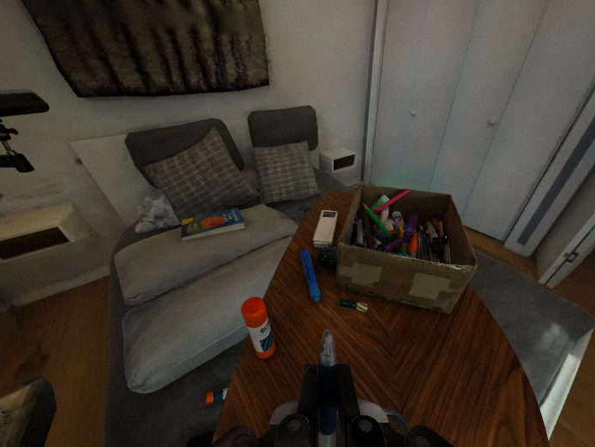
[INFO] sideways move to the cardboard box at pixel (417, 288): 5.8 inches to the right
[INFO] the cardboard box at pixel (417, 288) camera depth: 13.6 inches
